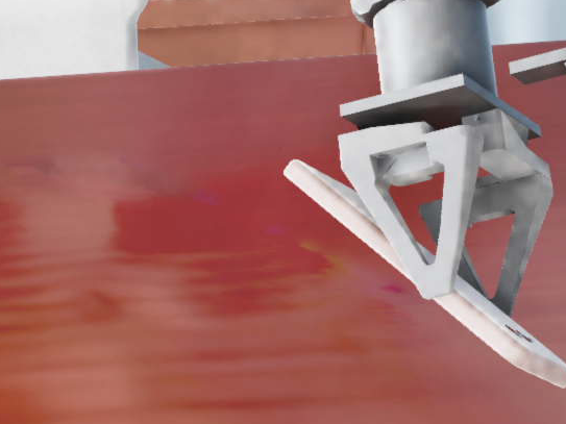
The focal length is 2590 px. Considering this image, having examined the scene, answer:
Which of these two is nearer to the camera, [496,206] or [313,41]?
[496,206]

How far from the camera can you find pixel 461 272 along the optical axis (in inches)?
51.25

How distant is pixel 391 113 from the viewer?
125.2 centimetres

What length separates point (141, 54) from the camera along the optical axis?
7.347ft

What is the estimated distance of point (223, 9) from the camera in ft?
7.50

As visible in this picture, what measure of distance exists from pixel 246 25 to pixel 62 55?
546mm

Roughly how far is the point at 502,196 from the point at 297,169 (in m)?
0.11

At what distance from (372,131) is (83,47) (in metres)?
0.59

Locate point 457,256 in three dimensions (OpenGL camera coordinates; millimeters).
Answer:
(82, -21, -1214)

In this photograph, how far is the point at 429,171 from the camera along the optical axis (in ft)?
4.02

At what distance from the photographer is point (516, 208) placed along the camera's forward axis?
1.30 metres

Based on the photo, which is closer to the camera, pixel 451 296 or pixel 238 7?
pixel 451 296

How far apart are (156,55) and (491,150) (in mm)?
1099

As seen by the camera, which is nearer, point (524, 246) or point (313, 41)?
point (524, 246)

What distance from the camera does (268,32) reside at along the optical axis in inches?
91.71

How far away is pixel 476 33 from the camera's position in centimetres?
127.3

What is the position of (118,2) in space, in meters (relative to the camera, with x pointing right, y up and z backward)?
(-0.112, 0.143, -1.772)
